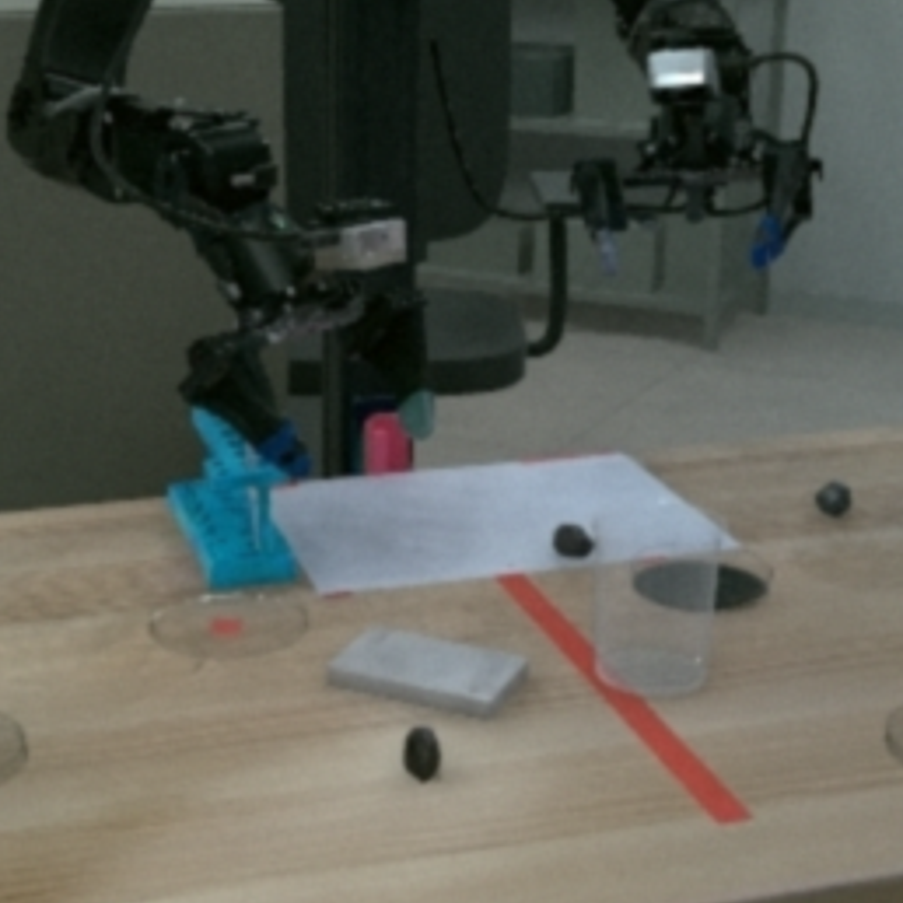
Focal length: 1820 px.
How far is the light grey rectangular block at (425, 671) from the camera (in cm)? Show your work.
Real size: about 10.4 cm
Edge pixels: (339, 654), (517, 691)
Apparent size = sqrt((517 - 339)^2 + (691 - 654)^2) = 182 px
Distance = focal length * real size / apparent size = 1820 * 10.4 / 182 = 104.0 cm
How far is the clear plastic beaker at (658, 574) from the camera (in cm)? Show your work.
Real size: about 11.5 cm
Edge pixels: (658, 500), (658, 695)
Apparent size = 695 - 500 = 195 px
Distance = focal length * real size / apparent size = 1820 * 11.5 / 195 = 107.3 cm
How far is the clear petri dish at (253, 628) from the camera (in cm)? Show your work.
Real size: about 9.7 cm
Edge pixels: (150, 619), (308, 619)
Apparent size = 308 - 150 = 158 px
Distance = focal length * real size / apparent size = 1820 * 9.7 / 158 = 111.7 cm
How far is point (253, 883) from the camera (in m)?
0.84
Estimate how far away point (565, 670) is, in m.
1.06
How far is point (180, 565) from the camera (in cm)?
121.5
